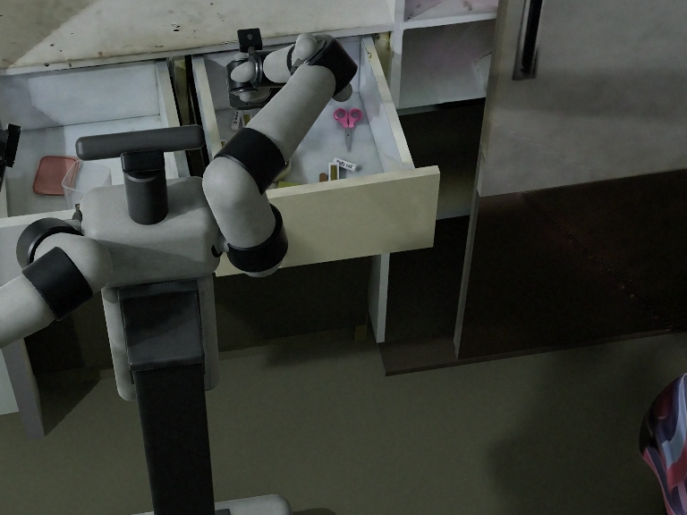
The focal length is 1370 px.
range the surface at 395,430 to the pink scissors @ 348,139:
0.90 m
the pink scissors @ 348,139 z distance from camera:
2.77 m
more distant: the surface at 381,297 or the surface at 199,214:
the surface at 381,297
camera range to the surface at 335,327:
3.45 m
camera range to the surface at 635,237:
3.25 m
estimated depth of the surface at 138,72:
2.71 m
